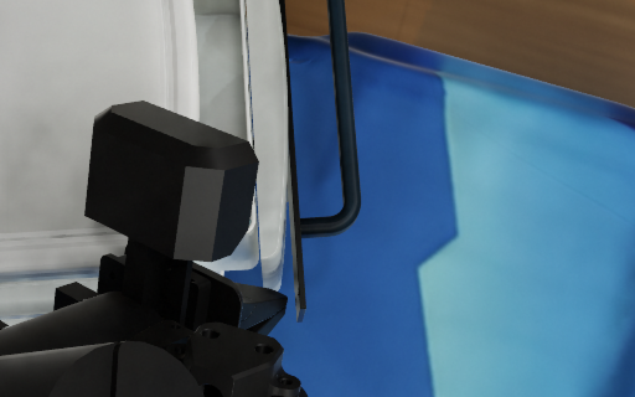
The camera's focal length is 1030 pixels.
1. Work out how far pixel (163, 91) is from the camera's viewpoint. Use cm. Return JSON.
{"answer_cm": 42.7}
2. Compare pixel (409, 341) with pixel (277, 207): which one is closer to the camera? Return JSON.
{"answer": "pixel (277, 207)"}
3. closer to camera: pixel (148, 331) or pixel (212, 124)? Return JSON.
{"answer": "pixel (148, 331)"}
4. If you measured straight from pixel (163, 91) to pixel (519, 88) with a ruler, what would you get in cm? Return JSON.
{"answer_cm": 31.1}
